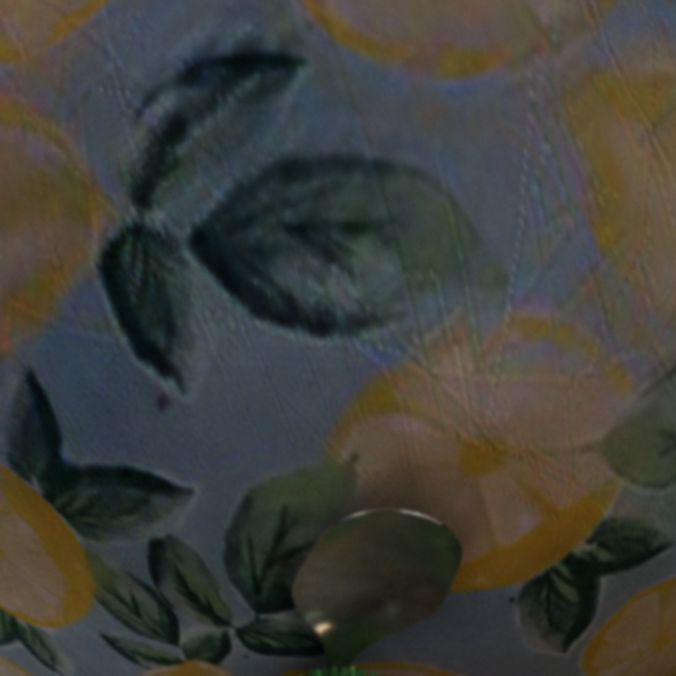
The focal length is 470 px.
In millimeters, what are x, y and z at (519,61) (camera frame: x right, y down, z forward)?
(34, -57, 80)

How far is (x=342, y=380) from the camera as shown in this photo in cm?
9.8

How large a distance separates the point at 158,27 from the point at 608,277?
0.350ft

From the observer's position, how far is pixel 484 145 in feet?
0.28

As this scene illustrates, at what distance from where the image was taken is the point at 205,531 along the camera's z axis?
111 millimetres

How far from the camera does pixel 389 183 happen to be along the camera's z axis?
8.7 cm

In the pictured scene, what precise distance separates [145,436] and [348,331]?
53 mm

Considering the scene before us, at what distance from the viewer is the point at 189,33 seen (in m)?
0.08

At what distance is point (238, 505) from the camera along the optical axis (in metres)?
0.11

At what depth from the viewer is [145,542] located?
113 mm

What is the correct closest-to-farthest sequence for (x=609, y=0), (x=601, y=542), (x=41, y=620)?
(x=609, y=0) < (x=601, y=542) < (x=41, y=620)

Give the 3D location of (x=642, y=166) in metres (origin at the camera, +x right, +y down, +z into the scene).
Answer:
(0.063, -0.040, 0.083)

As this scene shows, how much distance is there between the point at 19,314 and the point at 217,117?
65mm

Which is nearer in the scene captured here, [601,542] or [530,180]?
[530,180]

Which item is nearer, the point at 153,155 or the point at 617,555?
the point at 153,155

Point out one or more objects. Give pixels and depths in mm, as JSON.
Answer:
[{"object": "silver spoon", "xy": [375, 558], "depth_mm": 97}]

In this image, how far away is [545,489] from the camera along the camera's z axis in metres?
0.10

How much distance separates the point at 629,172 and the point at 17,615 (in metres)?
0.23
